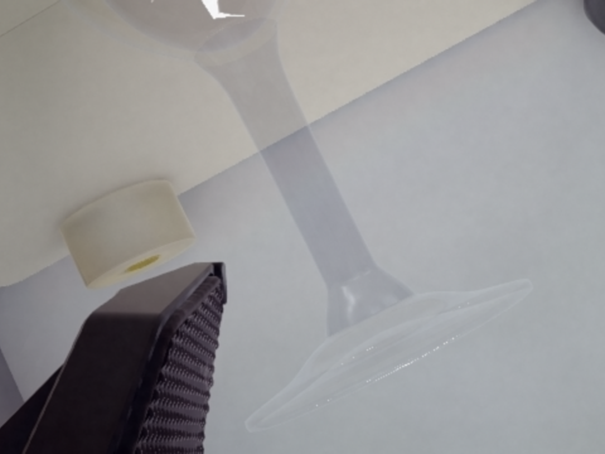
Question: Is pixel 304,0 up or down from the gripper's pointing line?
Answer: down

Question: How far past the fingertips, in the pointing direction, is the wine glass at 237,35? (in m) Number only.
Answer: 0.085

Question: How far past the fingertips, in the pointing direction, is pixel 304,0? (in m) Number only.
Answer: 0.360

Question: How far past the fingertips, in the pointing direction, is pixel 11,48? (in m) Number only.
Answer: 0.249

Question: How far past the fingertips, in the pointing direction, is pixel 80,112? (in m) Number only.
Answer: 0.331

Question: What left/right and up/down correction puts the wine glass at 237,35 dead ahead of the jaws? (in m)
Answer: left: 0.034 and up: 0.008

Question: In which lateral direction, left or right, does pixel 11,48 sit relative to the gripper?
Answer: left

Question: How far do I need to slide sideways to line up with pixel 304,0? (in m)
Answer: left: 0.036

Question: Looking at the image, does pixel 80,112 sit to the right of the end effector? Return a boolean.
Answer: False

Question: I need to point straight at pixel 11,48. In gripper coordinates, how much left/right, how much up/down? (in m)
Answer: left: 0.154 and down: 0.048

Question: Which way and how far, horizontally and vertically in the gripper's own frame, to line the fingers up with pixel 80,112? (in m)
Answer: left: 0.160 and down: 0.111

